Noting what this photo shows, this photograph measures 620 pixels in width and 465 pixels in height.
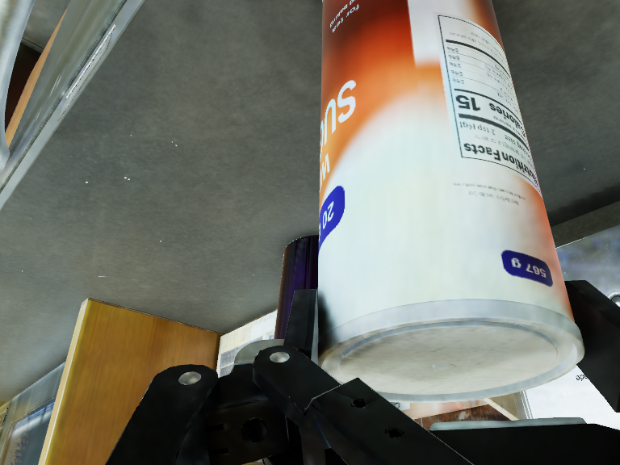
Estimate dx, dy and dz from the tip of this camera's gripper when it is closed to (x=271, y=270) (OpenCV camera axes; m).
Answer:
(-0.078, 0.014, 0.351)

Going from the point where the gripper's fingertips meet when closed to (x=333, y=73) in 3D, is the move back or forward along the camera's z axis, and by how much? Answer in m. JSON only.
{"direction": "forward", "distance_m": 0.024}

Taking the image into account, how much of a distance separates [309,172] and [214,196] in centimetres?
8.1

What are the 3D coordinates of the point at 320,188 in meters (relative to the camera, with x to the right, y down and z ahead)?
(0.004, -0.015, 0.182)

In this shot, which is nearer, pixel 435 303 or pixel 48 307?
pixel 435 303

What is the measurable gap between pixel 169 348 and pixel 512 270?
21.85 inches

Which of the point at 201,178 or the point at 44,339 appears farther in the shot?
the point at 44,339

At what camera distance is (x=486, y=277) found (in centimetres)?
12.7

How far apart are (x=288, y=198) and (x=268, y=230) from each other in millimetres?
52

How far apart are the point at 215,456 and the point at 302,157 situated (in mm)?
274

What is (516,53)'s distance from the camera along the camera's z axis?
284 millimetres

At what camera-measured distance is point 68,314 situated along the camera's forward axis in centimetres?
63.4

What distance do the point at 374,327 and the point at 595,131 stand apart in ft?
0.926

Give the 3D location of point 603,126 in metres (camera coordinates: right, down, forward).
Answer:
(0.190, -0.069, 0.330)

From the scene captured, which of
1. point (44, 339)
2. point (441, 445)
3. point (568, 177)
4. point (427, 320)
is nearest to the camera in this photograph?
point (441, 445)

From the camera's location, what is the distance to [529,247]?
137 mm

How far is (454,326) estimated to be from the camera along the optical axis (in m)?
0.127

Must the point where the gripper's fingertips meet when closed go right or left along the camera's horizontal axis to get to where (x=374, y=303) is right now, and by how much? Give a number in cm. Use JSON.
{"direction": "left", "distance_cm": 2.4}

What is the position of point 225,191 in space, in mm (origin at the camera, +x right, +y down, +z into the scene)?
(-64, -31, 408)

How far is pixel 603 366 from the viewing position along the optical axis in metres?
0.133

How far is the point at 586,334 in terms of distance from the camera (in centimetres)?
14.2

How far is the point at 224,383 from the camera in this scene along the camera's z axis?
12.0 centimetres

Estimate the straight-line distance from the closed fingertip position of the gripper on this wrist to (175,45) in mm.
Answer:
206

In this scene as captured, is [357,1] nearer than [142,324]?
Yes

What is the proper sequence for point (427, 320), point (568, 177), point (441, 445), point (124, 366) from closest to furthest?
1. point (441, 445)
2. point (427, 320)
3. point (568, 177)
4. point (124, 366)

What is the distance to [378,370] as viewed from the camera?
0.159 m

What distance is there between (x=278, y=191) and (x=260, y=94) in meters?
0.101
